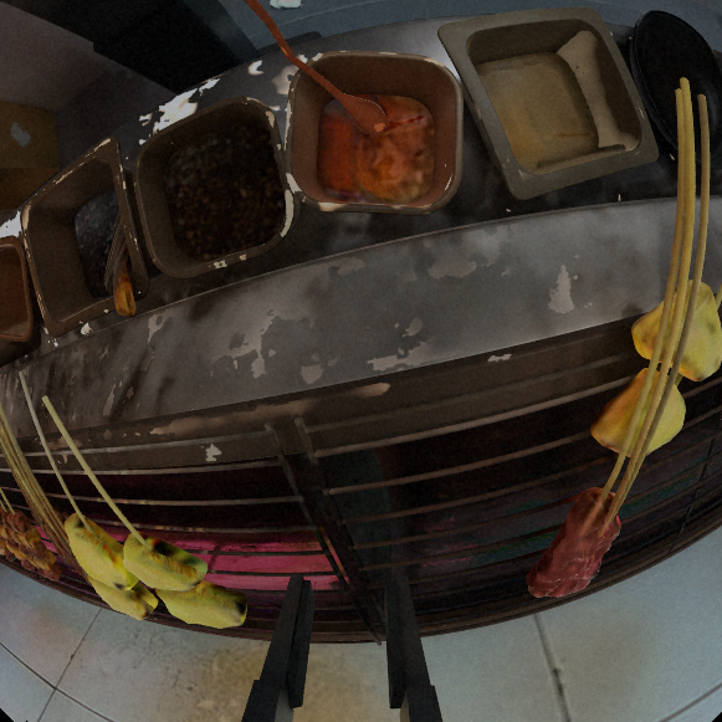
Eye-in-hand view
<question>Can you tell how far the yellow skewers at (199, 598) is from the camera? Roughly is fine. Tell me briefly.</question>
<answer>Roughly 18cm.</answer>
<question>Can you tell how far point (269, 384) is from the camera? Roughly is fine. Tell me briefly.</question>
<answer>Roughly 17cm.</answer>
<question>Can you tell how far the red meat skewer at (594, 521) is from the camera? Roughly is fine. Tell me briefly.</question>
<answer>Roughly 12cm.</answer>
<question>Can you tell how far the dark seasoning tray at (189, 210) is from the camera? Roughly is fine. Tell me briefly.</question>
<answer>Roughly 27cm.</answer>
